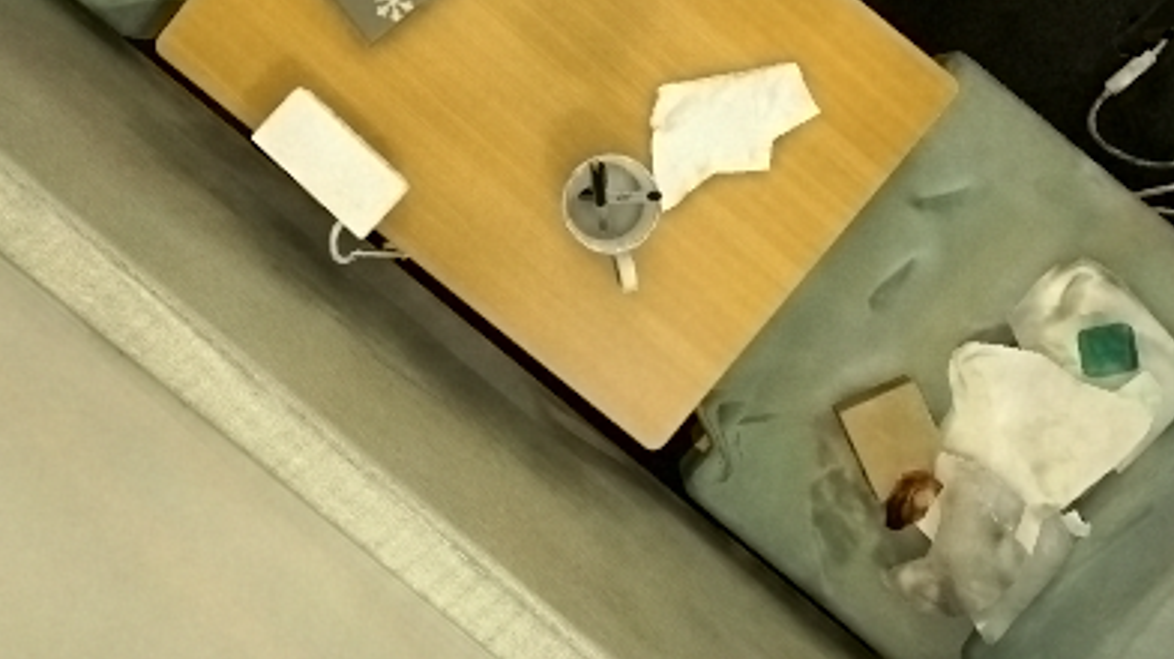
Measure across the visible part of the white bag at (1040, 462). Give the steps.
Physical size: about 30.3 cm
Opposite edges: (1011, 622), (1058, 365)
Size in pixels = sqrt((1058 - 1011)^2 + (622 - 365)^2) = 261 px
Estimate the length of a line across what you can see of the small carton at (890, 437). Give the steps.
Physical size: about 9.8 cm
Opposite edges: (853, 454), (931, 419)
Size in pixels = sqrt((931 - 853)^2 + (454 - 419)^2) = 85 px
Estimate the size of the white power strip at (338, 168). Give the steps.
Physical size: about 14.1 cm
Opposite edges: (275, 110), (386, 212)
Size in pixels = sqrt((386 - 275)^2 + (212 - 110)^2) = 151 px
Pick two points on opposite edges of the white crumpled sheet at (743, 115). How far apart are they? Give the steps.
Physical size: about 16.6 cm
Opposite edges: (653, 152), (807, 89)
Size in pixels = sqrt((807 - 653)^2 + (152 - 89)^2) = 166 px
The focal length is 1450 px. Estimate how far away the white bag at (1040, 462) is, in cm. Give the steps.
Distance from the camera = focal length * physical size / size in pixels = 1450 * 30.3 / 261 = 168.3 cm
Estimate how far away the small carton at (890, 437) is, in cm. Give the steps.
Distance from the camera = focal length * physical size / size in pixels = 1450 * 9.8 / 85 = 167.2 cm
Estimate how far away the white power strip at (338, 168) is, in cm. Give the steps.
Distance from the camera = focal length * physical size / size in pixels = 1450 * 14.1 / 151 = 135.4 cm
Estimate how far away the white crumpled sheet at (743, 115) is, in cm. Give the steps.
Distance from the camera = focal length * physical size / size in pixels = 1450 * 16.6 / 166 = 145.0 cm
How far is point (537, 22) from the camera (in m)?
1.43
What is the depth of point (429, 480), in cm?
121.8
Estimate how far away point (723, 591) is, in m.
1.64
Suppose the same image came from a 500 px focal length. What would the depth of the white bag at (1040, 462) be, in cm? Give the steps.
Distance from the camera = focal length * physical size / size in pixels = 500 * 30.3 / 261 = 58.0 cm
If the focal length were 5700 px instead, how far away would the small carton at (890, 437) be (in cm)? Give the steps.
Distance from the camera = focal length * physical size / size in pixels = 5700 * 9.8 / 85 = 657.2 cm
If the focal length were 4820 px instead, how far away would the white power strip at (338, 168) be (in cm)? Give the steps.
Distance from the camera = focal length * physical size / size in pixels = 4820 * 14.1 / 151 = 450.1 cm
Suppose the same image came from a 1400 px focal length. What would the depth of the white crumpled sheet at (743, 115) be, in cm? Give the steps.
Distance from the camera = focal length * physical size / size in pixels = 1400 * 16.6 / 166 = 140.0 cm
